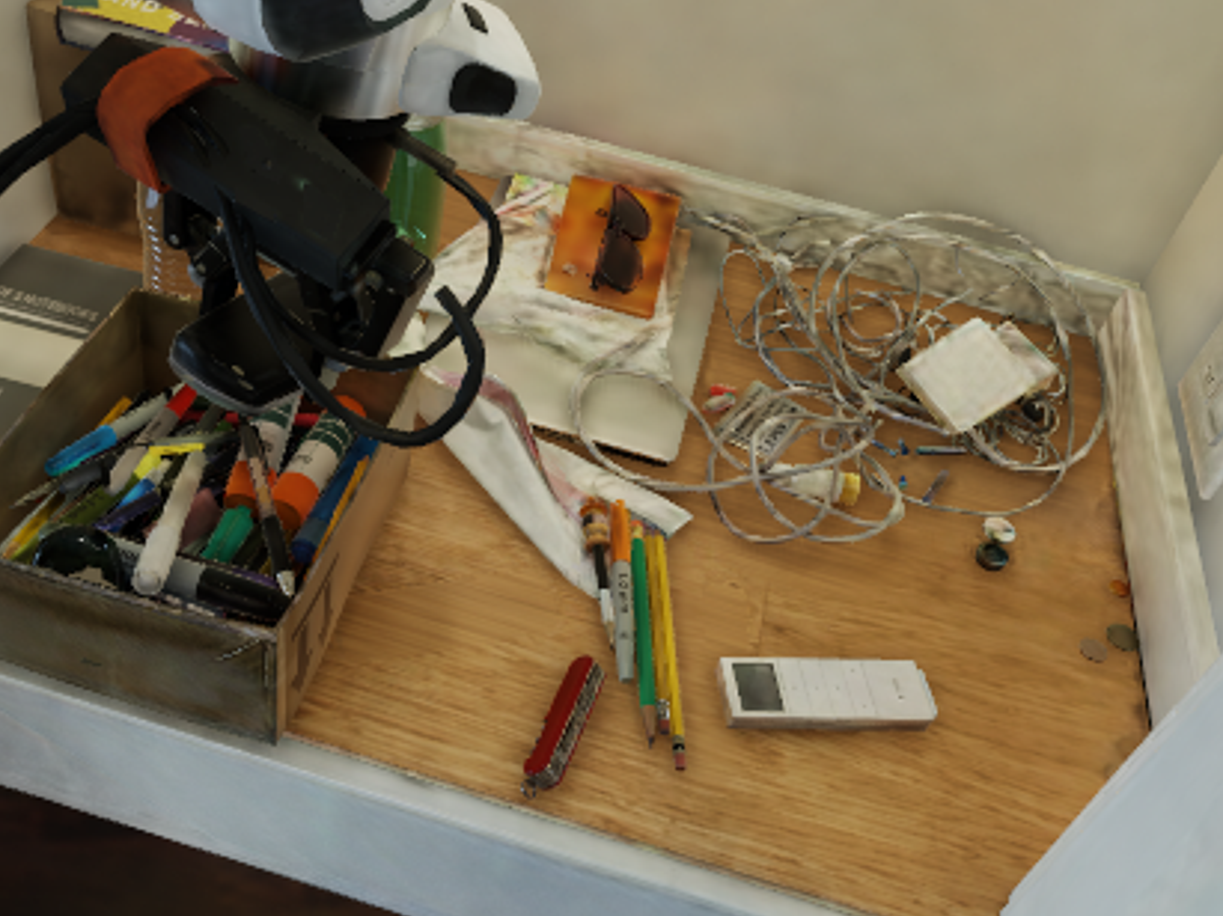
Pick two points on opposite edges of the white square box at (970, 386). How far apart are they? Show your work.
Real size ≈ 7.1 cm
Edges: (939, 339), (990, 415)
Size in pixels = √((990 − 939)² + (415 − 339)²) = 92 px
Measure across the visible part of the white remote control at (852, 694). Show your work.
Real size ≈ 13.4 cm
Edges: (720, 691), (930, 696)
Size in pixels = √((930 − 720)² + (696 − 691)²) = 210 px
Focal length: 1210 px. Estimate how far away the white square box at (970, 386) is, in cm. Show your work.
Depth = focal length × real size ÷ size in pixels = 1210 × 7.1 ÷ 92 = 93.4 cm
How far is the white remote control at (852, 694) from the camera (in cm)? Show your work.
Depth = focal length × real size ÷ size in pixels = 1210 × 13.4 ÷ 210 = 77.2 cm
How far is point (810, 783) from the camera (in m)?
0.72
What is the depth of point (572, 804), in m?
0.69
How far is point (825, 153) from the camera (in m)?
1.05
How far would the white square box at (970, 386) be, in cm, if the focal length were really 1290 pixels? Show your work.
Depth = focal length × real size ÷ size in pixels = 1290 × 7.1 ÷ 92 = 99.6 cm
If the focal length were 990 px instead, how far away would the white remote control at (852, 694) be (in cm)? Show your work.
Depth = focal length × real size ÷ size in pixels = 990 × 13.4 ÷ 210 = 63.2 cm
